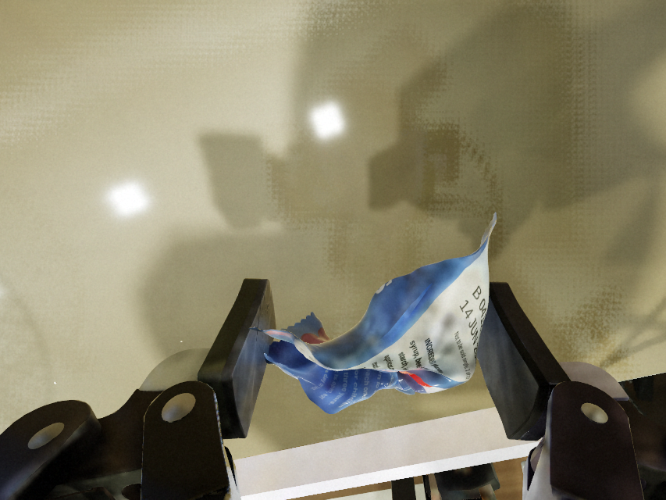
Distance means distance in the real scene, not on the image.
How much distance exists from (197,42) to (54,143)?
69 mm

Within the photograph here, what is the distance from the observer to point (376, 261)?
0.525ft

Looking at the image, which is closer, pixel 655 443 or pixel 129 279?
pixel 655 443

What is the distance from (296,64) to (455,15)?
0.054 metres

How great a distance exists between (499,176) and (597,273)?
0.231ft

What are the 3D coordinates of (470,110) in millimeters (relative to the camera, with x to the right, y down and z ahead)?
(49, -50, 126)

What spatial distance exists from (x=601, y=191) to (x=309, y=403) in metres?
0.179

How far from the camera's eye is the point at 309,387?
0.322ft

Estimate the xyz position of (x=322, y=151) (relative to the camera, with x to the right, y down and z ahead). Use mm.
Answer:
(-4, -37, 137)

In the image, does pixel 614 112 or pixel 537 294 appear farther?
pixel 537 294

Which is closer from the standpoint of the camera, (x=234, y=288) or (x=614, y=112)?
(x=614, y=112)

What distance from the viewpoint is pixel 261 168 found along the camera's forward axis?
0.142 metres

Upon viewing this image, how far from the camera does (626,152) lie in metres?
0.130

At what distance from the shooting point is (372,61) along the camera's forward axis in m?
0.121

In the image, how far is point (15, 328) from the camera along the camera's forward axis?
0.191m

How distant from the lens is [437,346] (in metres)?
0.080

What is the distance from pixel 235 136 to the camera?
137mm
